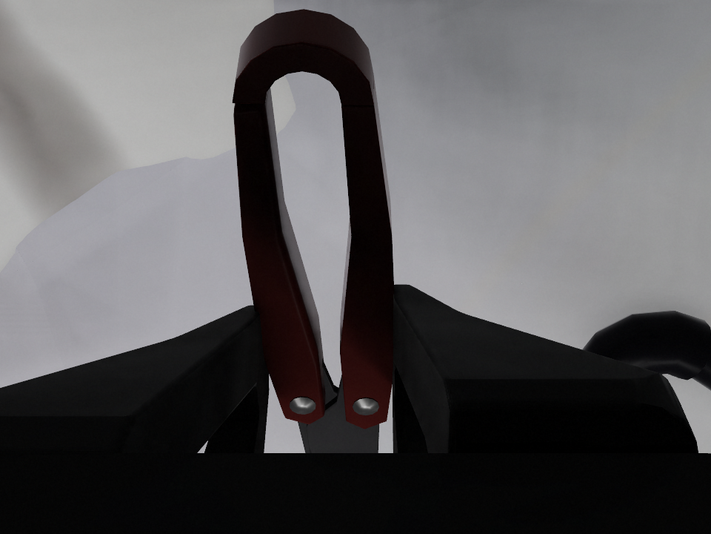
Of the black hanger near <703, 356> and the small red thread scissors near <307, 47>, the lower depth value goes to the small red thread scissors.
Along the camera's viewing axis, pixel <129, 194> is 0.238 metres out.
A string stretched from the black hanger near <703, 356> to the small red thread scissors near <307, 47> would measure 0.121 metres.
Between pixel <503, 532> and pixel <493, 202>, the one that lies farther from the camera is pixel <493, 202>.
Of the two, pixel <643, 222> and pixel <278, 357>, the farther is pixel <643, 222>.
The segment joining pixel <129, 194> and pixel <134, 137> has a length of 0.016 metres.
